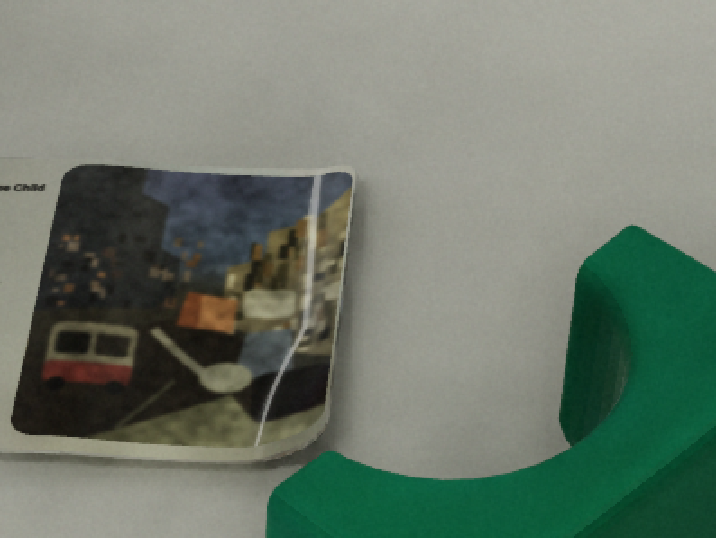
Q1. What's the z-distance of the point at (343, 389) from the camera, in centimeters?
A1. 44.6 cm

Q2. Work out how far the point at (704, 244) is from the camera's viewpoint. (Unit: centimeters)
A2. 46.5 cm

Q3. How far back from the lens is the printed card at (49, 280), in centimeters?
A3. 45.8 cm

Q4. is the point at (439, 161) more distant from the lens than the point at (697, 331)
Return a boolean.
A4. True

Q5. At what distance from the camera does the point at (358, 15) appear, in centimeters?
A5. 50.2 cm

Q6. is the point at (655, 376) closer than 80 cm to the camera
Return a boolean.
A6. True

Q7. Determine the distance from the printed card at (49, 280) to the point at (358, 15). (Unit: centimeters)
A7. 6.9 cm

